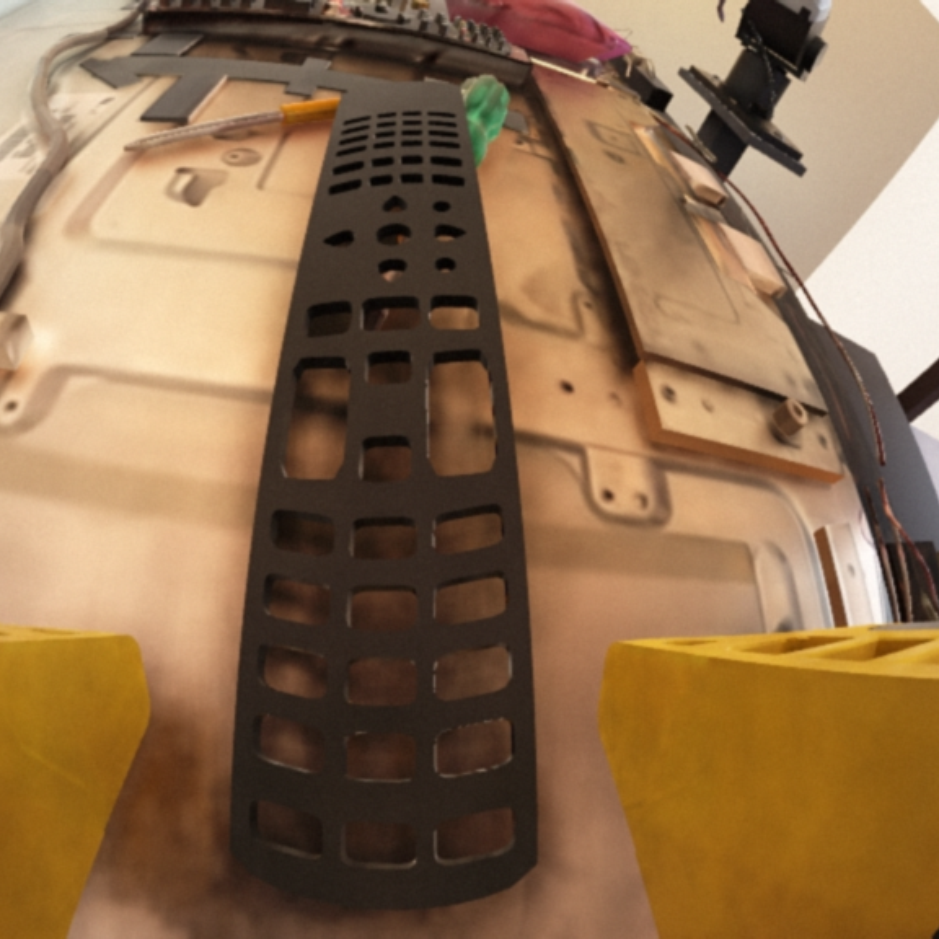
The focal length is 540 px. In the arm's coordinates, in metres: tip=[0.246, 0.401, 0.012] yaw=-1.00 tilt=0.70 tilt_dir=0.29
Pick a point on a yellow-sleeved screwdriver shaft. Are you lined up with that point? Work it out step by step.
Yellow-sleeved screwdriver shaft: at (315, 111)
Spot straight below the gripper: (347, 699)
Offset right in the picture ≈ -0.027 m
Offset up in the picture ≈ 0.215 m
Picture right, in the arm's axes = (cos(yaw), sin(yaw)) = (cos(-1.00), sin(-1.00)) = (0.540, -0.841)
Picture up, in the arm's axes = (-sin(yaw), cos(yaw)) = (0.841, 0.540)
Move = offset right × picture right + offset up × picture up = -0.027 × (0.540, -0.841) + 0.215 × (0.841, 0.540) = (0.166, 0.139) m
Goal = tip + move = (0.246, 0.401) + (0.166, 0.139) = (0.412, 0.540) m
Length of the move = √(0.166² + 0.139²) = 0.217 m
Lined up (within 0.02 m)? 0.217 ≥ 0.02, so no
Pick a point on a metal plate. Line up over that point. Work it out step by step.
Metal plate: at (701, 321)
Spot straight below the gripper: (347, 699)
Offset right in the picture ≈ 0.118 m
Offset up in the picture ≈ 0.120 m
Picture right, in the arm's axes = (cos(yaw), sin(yaw)) = (cos(-1.00), sin(-1.00)) = (0.540, -0.841)
Picture up, in the arm's axes = (-sin(yaw), cos(yaw)) = (0.841, 0.540)
Move = offset right × picture right + offset up × picture up = 0.118 × (0.540, -0.841) + 0.120 × (0.841, 0.540) = (0.165, -0.034) m
Goal = tip + move = (0.246, 0.401) + (0.165, -0.034) = (0.411, 0.367) m
Length of the move = √(0.165² + (-0.034)²) = 0.168 m
Already lined up (within 0.02 m)? 0.168 ≥ 0.02, so no
